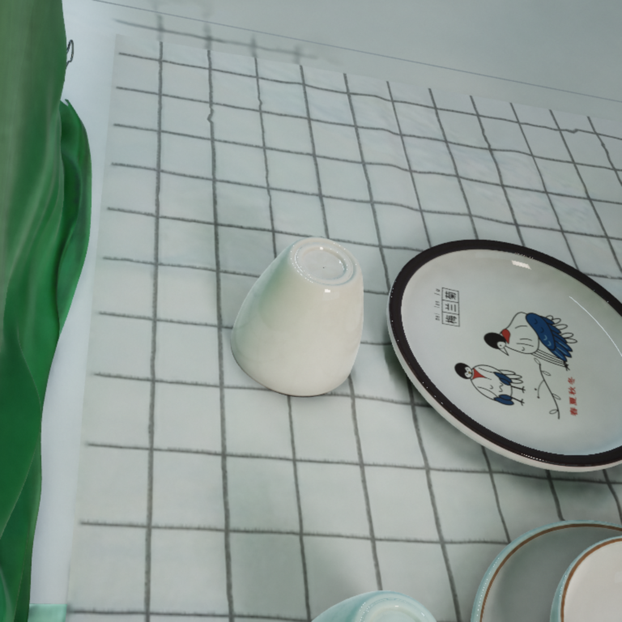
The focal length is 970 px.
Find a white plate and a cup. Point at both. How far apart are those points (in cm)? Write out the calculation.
White plate: pixel (551, 329), depth ≈ 65.3 cm
Cup: pixel (315, 333), depth ≈ 53.3 cm
Difference across the image ≈ 16.0 cm
Depth difference = 65.3 - 53.3 = 12.0 cm
Straight-line distance = √(difference across the image² + depth difference²) = √(16.0² + 12.0²) = 20.0 cm
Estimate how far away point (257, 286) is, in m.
0.55
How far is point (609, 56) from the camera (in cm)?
98.8
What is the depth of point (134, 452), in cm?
50.7
